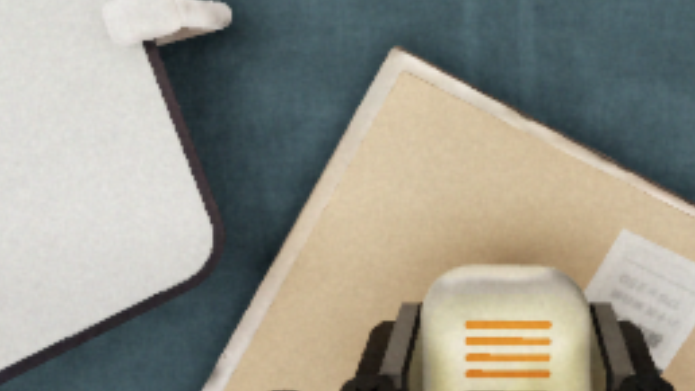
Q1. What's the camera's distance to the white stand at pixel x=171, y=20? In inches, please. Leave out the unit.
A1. 7.3

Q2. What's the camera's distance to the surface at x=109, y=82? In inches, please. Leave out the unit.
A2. 7.5

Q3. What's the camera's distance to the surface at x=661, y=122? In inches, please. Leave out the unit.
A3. 8.3

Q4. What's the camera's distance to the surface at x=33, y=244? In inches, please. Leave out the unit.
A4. 7.4

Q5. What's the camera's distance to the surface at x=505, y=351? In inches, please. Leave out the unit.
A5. 7.2

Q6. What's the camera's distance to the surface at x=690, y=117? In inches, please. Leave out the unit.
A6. 8.2

